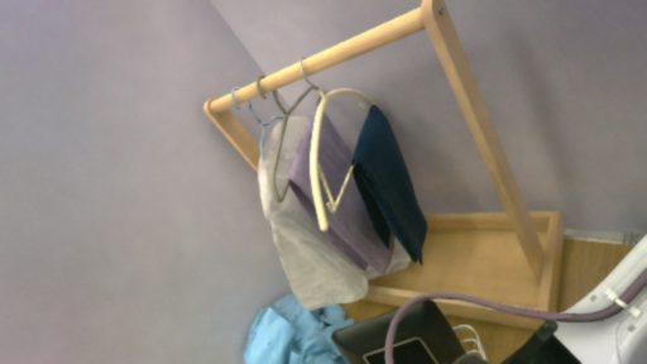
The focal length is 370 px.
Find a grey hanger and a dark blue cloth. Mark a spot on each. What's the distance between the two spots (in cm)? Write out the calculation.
Grey hanger: at (286, 118), depth ≈ 70.7 cm
Dark blue cloth: at (383, 183), depth ≈ 69.1 cm
Gap across the image ≈ 22.1 cm
Depth gap = 70.7 − 69.1 = 1.6 cm
Straight-line distance = √(gap across the image² + depth gap²) = √(22.1² + 1.6²) = 22.2 cm
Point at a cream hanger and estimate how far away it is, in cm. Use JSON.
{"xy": [314, 157], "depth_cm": 52.8}
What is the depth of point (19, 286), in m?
0.621
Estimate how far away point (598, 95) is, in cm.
56.4
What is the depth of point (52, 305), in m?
0.651
